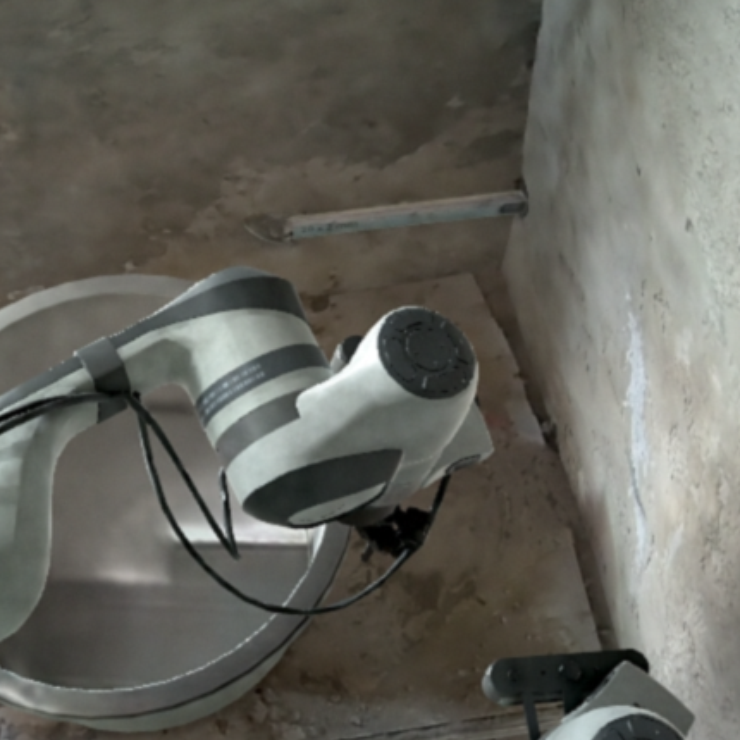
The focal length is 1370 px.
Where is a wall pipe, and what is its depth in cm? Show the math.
Pixel: (363, 222)
Edge pixels: (247, 229), (524, 209)
Apparent span = √((524 − 247)² + (229 − 209)²) = 278 px
True span ≈ 30.7 cm
Distance from the camera = focal length × true span ÷ apparent span = 1370 × 30.7 ÷ 278 = 151.3 cm
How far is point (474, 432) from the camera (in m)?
1.03
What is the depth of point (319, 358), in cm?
92.0
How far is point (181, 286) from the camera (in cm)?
143.1
